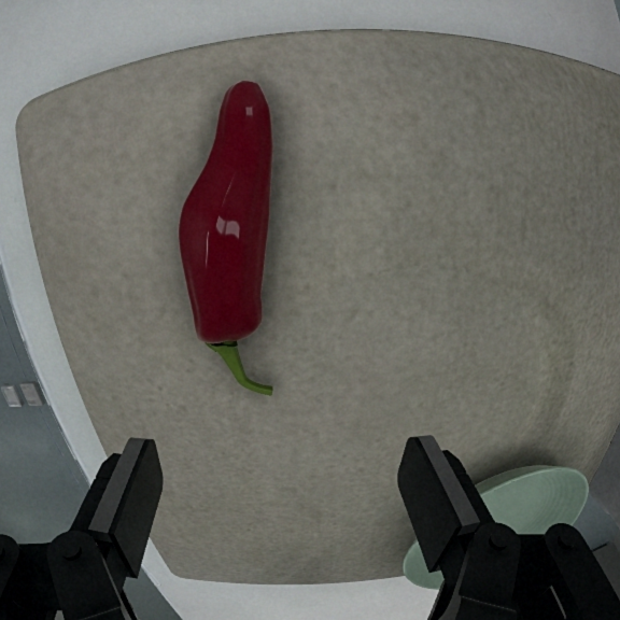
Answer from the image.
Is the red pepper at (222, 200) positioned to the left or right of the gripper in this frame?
left
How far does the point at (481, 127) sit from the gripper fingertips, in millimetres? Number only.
195
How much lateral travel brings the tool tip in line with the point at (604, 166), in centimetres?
22.0 right
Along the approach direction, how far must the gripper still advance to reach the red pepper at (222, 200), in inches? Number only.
3.1
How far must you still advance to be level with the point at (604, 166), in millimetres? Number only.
94
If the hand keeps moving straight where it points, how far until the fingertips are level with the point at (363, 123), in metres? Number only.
0.110
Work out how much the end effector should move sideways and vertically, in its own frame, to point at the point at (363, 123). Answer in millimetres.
46 right, then 112 up
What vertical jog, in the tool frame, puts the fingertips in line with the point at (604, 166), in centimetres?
11.5 up
